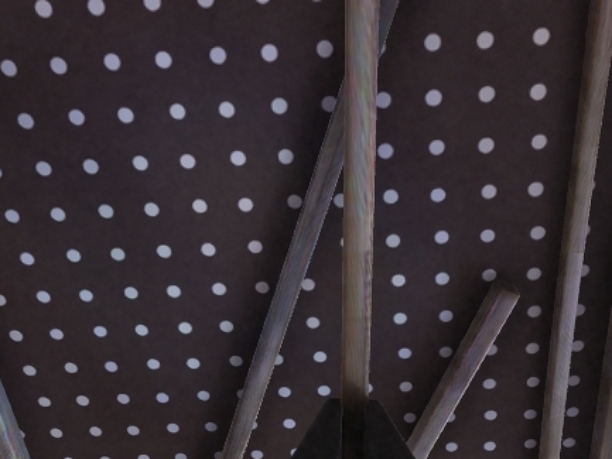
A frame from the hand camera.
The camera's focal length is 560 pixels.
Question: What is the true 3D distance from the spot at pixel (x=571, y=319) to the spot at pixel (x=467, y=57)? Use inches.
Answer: 2.9 inches

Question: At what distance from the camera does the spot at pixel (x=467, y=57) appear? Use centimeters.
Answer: 12.3 centimeters

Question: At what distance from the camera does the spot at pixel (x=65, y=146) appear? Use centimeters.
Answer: 14.0 centimeters

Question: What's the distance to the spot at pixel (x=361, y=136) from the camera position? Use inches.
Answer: 3.3 inches

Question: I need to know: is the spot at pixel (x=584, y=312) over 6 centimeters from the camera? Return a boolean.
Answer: true

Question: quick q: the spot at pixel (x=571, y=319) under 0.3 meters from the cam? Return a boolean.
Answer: true

